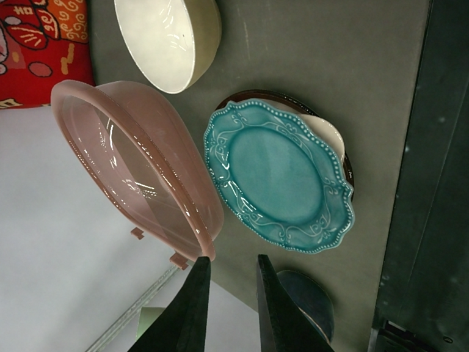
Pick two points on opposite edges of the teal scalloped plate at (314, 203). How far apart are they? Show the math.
Physical size ≈ 19.9 cm
Edges: (211, 114), (343, 237)
Size in the image = √((343 - 211)² + (237 - 114)²) = 180 px
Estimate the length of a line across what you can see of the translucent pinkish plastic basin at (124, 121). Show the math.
Physical size ≈ 28.2 cm
Edges: (91, 85), (214, 258)
Size in the image = √((214 - 91)² + (258 - 85)²) = 212 px
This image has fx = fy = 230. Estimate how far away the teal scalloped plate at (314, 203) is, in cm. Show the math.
Distance = focal length × physical size / size in the image = 230 × 19.9 / 180 = 25.4 cm
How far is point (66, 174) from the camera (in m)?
0.654
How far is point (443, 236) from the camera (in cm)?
21.9
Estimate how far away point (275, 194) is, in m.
0.295
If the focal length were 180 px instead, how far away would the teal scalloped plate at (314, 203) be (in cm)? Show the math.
Distance = focal length × physical size / size in the image = 180 × 19.9 / 180 = 19.9 cm
